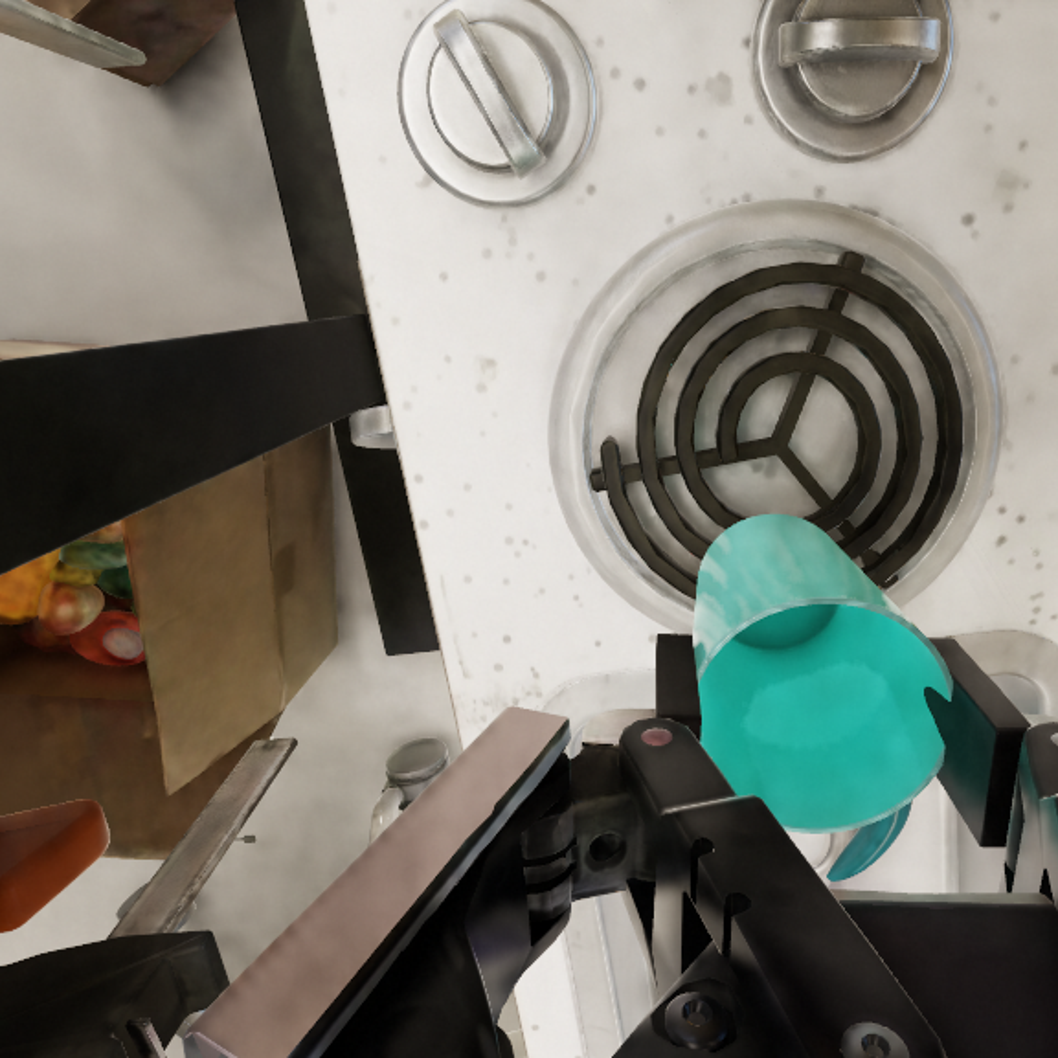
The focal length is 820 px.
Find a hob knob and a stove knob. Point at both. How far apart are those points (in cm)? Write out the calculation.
Hob knob: pixel (851, 54), depth: about 20.5 cm
Stove knob: pixel (465, 90), depth: about 21.1 cm
Offset in the image plane: about 9.8 cm
Depth offset = 21.1 - 20.5 = 0.6 cm
Distance = sqrt(offset in the image plane^2 + depth offset^2) = sqrt(9.8^2 + 0.6^2) = 9.8 cm
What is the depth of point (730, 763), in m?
0.16
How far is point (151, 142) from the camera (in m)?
0.74
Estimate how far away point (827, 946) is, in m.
0.07
